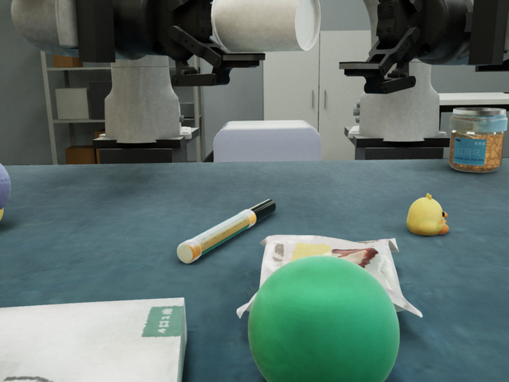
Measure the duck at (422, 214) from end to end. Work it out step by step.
True span: about 3.2 cm
Edges: (407, 216), (446, 212)
Span in the image = sqrt((446 - 407)^2 + (216 - 212)^2) = 39 px
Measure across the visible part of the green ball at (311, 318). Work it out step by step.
True span: about 5.9 cm
Edges: (248, 318), (398, 318)
Span in the image = 398 - 248 = 150 px
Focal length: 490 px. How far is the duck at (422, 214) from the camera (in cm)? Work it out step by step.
Depth = focal length * true span / span in the image = 490 * 3.2 / 39 = 40.2 cm
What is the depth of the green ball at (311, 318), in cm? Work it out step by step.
Depth = focal length * true span / span in the image = 490 * 5.9 / 150 = 19.3 cm
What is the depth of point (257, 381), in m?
0.22
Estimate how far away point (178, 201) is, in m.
0.54
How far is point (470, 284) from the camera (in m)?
0.32
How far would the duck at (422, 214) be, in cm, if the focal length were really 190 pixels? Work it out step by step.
Depth = focal length * true span / span in the image = 190 * 3.2 / 39 = 15.6 cm
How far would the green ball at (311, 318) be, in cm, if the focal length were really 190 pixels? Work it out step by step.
Depth = focal length * true span / span in the image = 190 * 5.9 / 150 = 7.5 cm
